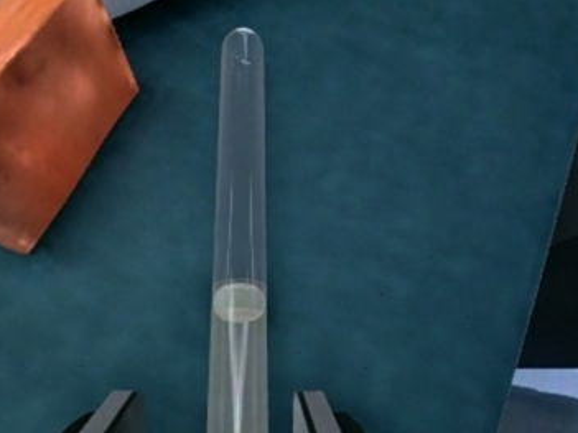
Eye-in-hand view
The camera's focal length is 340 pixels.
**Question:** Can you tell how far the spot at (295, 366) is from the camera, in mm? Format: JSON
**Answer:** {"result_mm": 115}

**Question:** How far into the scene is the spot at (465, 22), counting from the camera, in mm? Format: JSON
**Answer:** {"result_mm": 196}

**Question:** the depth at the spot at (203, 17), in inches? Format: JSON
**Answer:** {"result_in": 7.1}

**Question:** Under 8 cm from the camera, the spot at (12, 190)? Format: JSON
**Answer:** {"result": false}

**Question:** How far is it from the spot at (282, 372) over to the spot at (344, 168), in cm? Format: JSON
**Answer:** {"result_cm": 8.7}

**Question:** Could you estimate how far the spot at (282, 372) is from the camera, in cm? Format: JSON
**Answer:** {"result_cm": 11.3}

